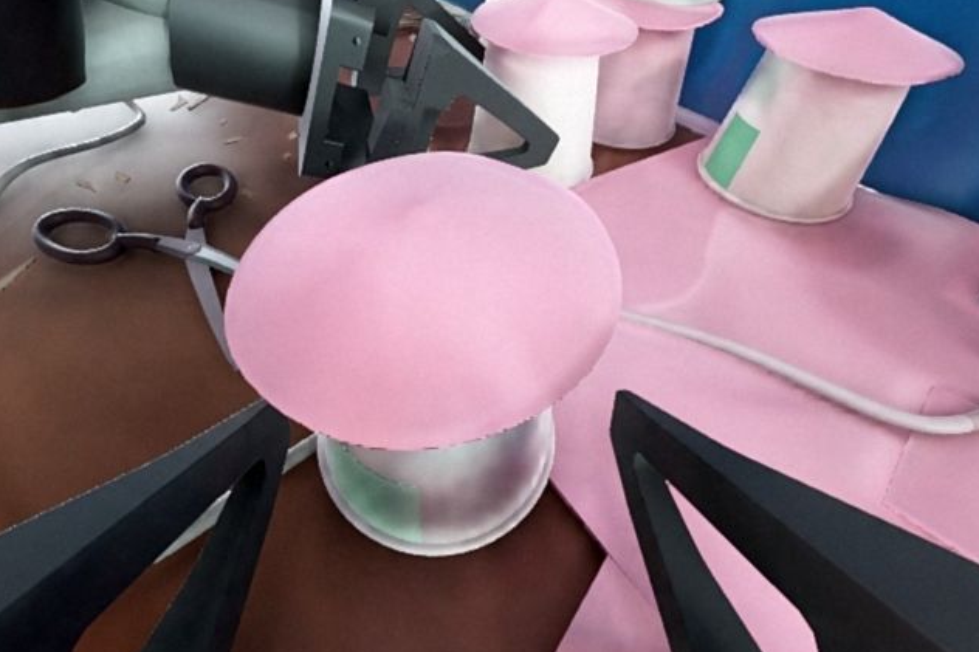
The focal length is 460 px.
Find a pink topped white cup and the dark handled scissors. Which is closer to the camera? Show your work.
Pink topped white cup: pixel (383, 355), depth: about 7.3 cm
Dark handled scissors: pixel (209, 257), depth: about 19.0 cm
Compare the depths: 7.3 < 19.0
Closer: pink topped white cup
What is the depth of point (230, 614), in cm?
8.5
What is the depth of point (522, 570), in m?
0.120
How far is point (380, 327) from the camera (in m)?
0.075
